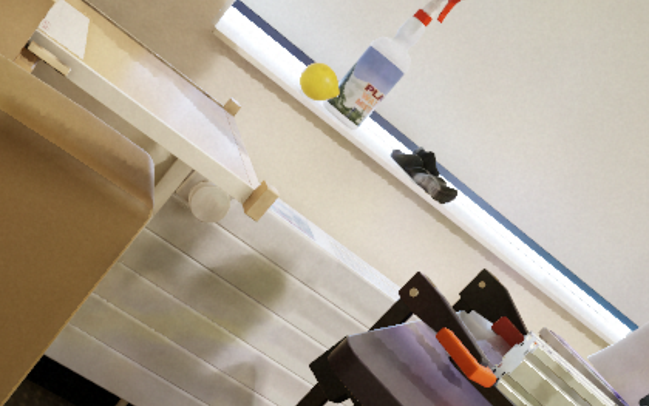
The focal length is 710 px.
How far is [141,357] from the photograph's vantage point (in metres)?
1.24

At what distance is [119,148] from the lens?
582mm

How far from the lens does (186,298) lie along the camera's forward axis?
3.988 feet

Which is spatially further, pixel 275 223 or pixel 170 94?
pixel 275 223

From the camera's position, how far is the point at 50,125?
0.52 metres

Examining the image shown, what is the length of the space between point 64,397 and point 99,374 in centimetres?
20.6

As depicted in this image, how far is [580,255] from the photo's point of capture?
1956mm

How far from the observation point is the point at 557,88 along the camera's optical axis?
1.78 metres

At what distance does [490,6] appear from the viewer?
1.67m

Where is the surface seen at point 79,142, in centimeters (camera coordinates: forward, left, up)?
(53.4, 19.0, 4.7)

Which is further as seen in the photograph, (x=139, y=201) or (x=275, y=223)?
(x=275, y=223)

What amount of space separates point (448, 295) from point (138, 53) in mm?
826

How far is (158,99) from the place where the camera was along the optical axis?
0.83 m

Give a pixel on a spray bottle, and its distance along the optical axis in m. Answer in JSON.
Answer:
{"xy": [377, 65], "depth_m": 1.325}

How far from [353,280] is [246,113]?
348mm

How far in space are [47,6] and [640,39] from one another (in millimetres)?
1517

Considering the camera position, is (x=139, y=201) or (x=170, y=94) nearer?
(x=139, y=201)

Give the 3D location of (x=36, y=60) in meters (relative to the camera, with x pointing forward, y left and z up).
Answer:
(0.694, 0.292, 0.145)
